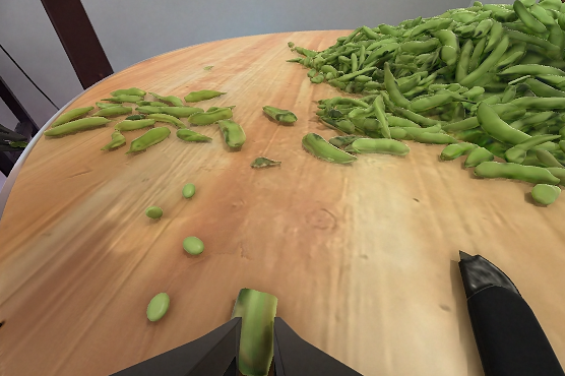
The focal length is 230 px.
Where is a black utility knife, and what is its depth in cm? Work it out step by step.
Position in the image: (495, 306)
Edges: (476, 344), (535, 315)
Span in the image = √((535 - 476)² + (344 - 315)²) = 66 px
Actual span ≈ 2.8 cm
Distance from the camera = focal length × actual span / span in the image = 230 × 2.8 / 66 = 9.8 cm
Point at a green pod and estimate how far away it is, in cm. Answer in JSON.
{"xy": [254, 362], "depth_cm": 8.4}
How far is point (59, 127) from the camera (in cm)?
23.2
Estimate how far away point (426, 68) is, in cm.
26.1
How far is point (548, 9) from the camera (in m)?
0.212
